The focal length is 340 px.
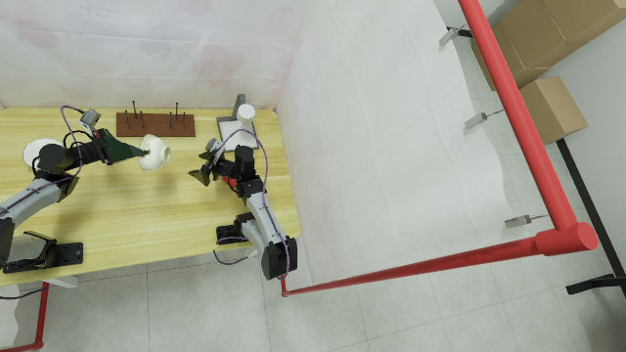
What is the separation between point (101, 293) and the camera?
169.8 cm

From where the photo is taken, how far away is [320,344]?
6.531 feet

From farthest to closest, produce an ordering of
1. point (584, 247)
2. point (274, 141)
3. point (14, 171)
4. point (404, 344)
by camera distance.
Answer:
point (404, 344) → point (274, 141) → point (14, 171) → point (584, 247)

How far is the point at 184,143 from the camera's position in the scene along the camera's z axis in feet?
4.46

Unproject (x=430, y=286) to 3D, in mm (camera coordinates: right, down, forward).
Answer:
(828, 780, 2402)

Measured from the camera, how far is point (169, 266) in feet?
6.08

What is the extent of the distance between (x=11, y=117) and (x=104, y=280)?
0.91 meters

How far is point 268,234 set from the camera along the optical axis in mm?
979

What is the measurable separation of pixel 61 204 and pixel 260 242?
2.240 feet

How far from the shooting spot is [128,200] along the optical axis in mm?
1211

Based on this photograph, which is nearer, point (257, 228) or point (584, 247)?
point (584, 247)

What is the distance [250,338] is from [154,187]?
107.5cm

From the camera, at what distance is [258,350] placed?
1863mm

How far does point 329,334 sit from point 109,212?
142.6 centimetres

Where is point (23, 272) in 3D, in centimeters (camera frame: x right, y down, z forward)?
(-87.5, 29.2, 103.5)

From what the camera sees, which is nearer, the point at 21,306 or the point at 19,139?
the point at 19,139

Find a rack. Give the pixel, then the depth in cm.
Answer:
(147,121), 132.6 cm

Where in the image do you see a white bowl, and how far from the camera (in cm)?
(157, 152), 101.4 cm

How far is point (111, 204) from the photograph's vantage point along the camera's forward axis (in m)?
1.19
